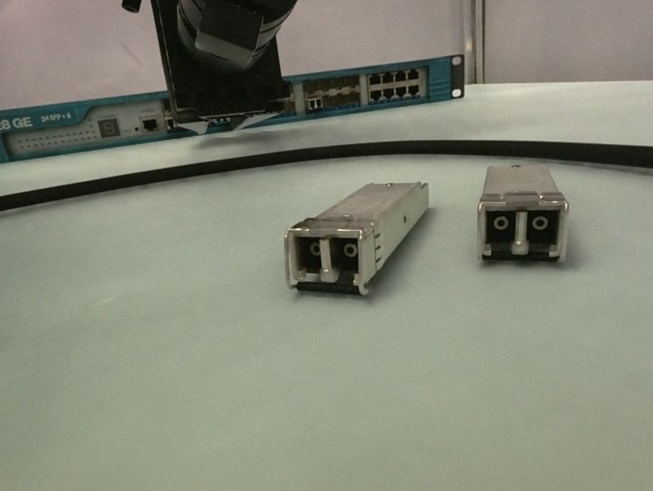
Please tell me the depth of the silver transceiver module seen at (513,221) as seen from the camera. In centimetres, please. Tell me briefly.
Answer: About 8.7 cm.
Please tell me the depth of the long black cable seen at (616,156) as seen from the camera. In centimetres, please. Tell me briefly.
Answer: About 14.3 cm.
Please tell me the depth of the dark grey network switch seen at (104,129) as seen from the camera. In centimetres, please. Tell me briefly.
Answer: About 42.6 cm.
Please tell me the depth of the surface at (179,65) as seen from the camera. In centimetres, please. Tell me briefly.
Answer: About 31.2 cm.
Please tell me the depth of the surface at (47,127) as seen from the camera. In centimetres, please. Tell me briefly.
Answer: About 41.2 cm.
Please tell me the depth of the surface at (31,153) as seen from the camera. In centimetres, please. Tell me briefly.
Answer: About 41.1 cm.
